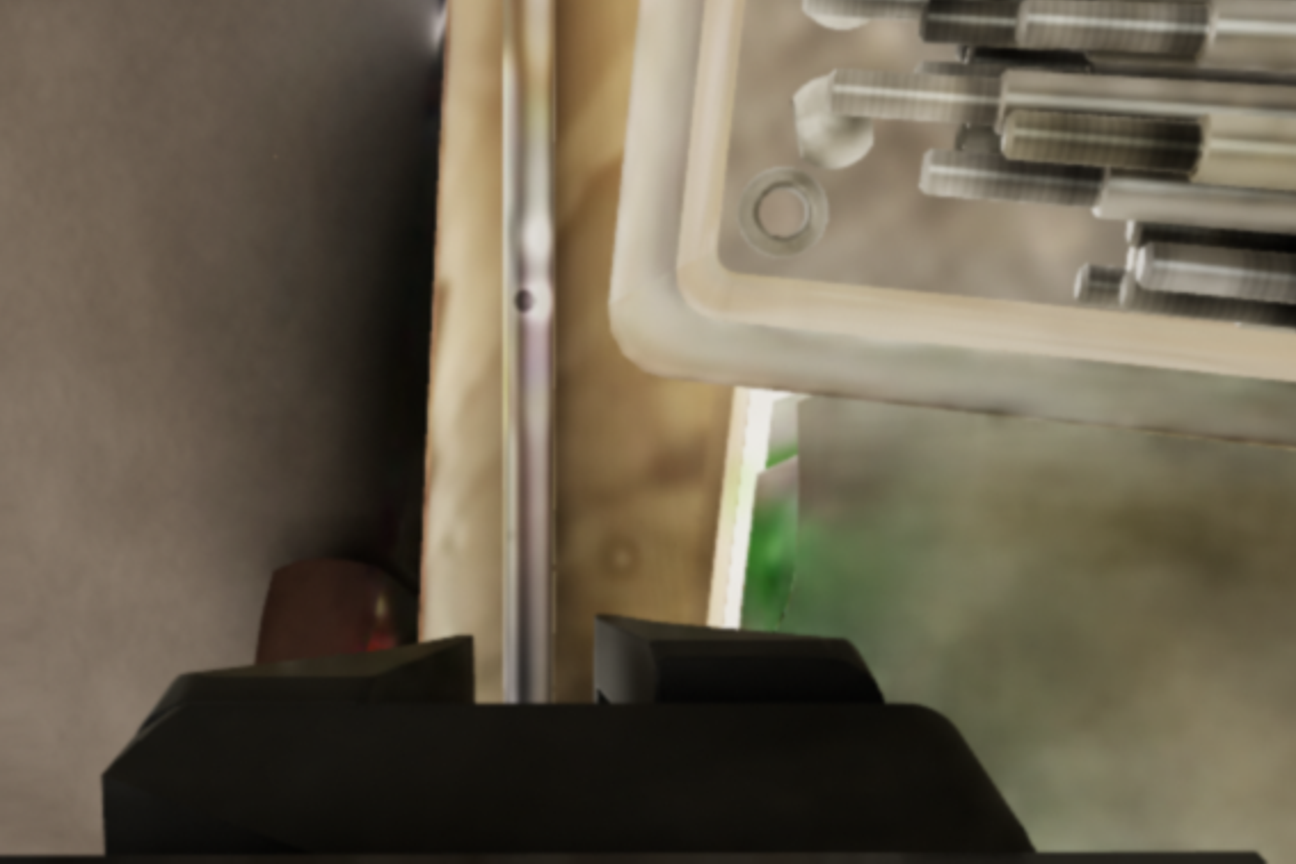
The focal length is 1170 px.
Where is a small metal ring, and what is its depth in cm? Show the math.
Pixel: (771, 245)
Edges: (782, 167), (782, 258)
Size in pixels = 258 − 167 = 91 px
Physical size ≈ 1.3 cm
Depth = focal length × physical size / size in pixels = 1170 × 1.3 / 91 = 16.7 cm
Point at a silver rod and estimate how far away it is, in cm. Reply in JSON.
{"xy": [520, 266], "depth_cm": 17.7}
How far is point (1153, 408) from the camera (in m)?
0.097
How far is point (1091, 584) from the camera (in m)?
0.138
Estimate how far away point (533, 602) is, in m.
0.182
